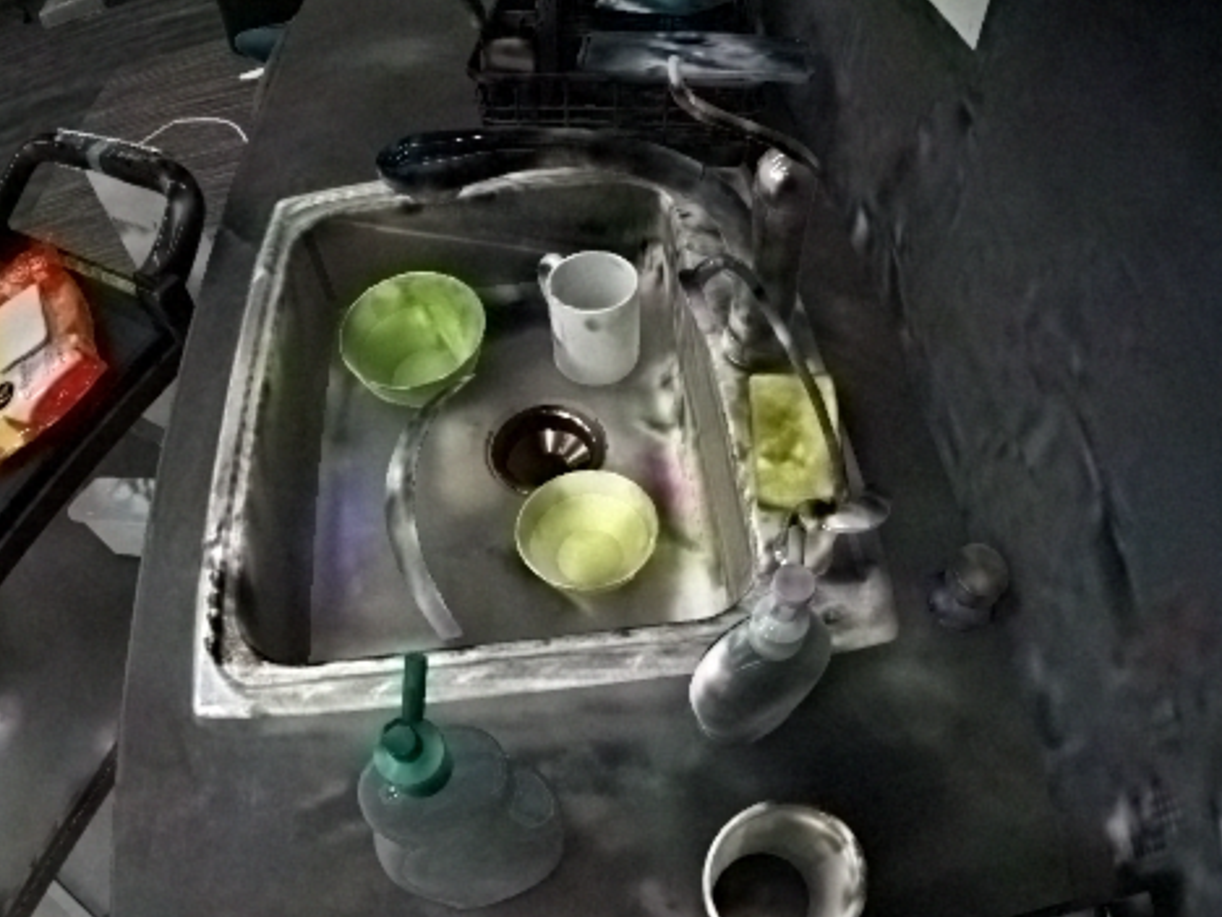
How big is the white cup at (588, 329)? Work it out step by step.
Physical span ≈ 12.8 cm
Edge pixels: (588, 251), (588, 386)
Span in pixels = 386 − 251 = 135 px
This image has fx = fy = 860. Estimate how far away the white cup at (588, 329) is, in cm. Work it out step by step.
Distance = focal length × physical span ÷ span in pixels = 860 × 12.8 ÷ 135 = 81.5 cm
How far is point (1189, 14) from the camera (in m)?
0.268
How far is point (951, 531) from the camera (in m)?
0.599
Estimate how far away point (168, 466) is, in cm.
61.4
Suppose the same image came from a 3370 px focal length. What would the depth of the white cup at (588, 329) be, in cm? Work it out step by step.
Distance = focal length × physical span ÷ span in pixels = 3370 × 12.8 ÷ 135 = 319.5 cm
